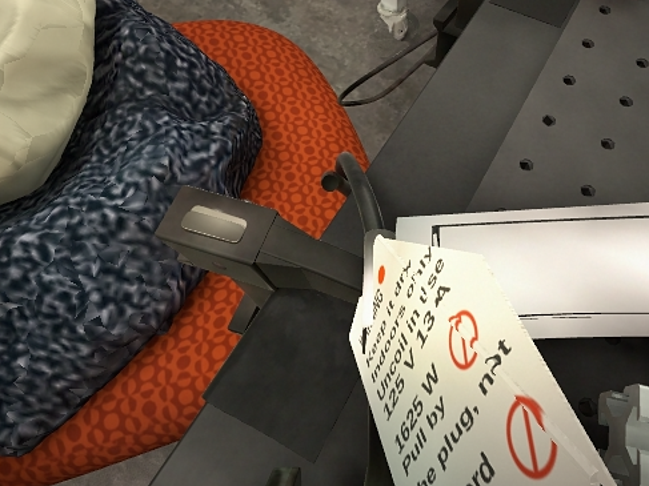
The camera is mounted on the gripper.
The camera sees pixel x=384, y=76 at a depth of 119.5 cm.
The distance separating the dark grey clamp at x=192, y=223 and pixel x=384, y=76 is roughly 116.8 cm.
The depth gap between the white warning tag at x=467, y=397 and the farther pixel x=220, y=28 is 52.4 cm.
The white warning tag at x=467, y=397 and pixel x=511, y=376 sit about 1.3 cm from each other.
Looking through the camera, the dark grey clamp at x=192, y=223 is about 13.4 cm away.
